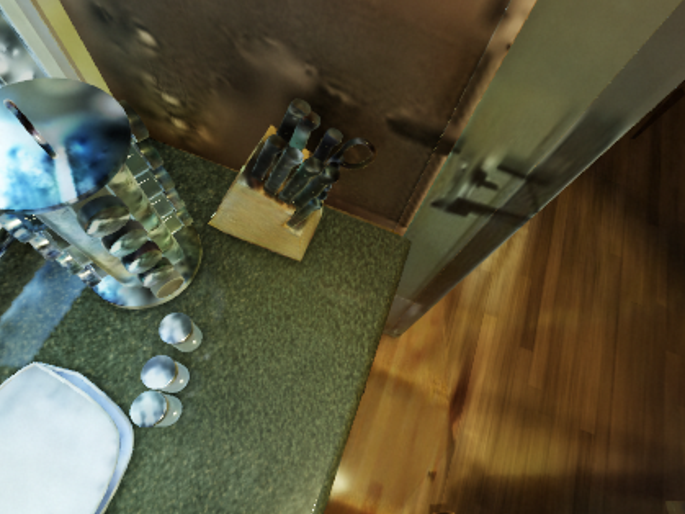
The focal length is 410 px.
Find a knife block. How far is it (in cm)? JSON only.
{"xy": [262, 197], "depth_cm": 57.2}
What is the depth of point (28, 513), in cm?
53.8
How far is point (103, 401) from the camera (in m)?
0.608
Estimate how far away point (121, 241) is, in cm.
46.6
